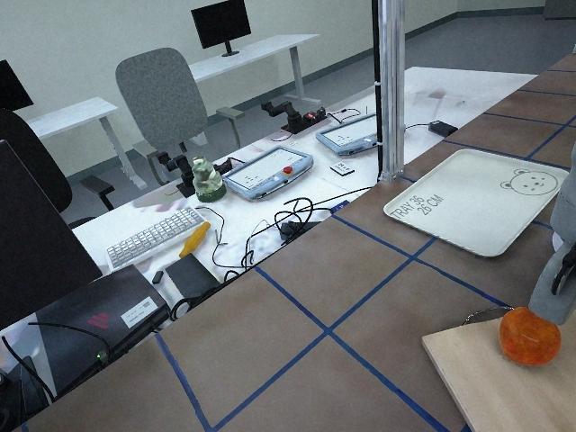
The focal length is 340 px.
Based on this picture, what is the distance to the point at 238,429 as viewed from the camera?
49.8 centimetres

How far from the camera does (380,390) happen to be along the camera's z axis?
0.50 metres

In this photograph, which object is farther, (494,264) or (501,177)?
(501,177)

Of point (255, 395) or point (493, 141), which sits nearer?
point (255, 395)

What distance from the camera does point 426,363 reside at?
52.2cm

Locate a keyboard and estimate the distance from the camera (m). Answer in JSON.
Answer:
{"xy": [174, 228], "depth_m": 1.056}

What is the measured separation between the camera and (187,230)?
1.05 meters

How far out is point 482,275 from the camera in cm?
63.1

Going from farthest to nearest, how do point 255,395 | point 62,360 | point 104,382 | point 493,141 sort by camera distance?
point 493,141 > point 62,360 > point 104,382 > point 255,395

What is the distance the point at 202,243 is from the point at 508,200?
805 mm

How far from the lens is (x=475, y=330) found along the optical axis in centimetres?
53.1

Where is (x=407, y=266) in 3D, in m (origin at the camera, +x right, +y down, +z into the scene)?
(0.240, 0.102, 0.683)

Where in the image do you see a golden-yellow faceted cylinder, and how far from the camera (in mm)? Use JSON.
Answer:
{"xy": [196, 240], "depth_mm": 986}

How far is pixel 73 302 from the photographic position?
0.87 meters

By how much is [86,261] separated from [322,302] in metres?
0.49

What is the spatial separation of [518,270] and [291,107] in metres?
1.20

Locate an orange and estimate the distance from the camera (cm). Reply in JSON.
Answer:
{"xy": [529, 344], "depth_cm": 44.2}

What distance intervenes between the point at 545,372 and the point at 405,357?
0.597ft

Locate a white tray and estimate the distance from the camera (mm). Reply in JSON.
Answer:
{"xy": [470, 193], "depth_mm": 824}

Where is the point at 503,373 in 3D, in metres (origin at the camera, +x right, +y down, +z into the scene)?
(0.301, 0.219, 0.474)

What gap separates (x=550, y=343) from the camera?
1.434 ft
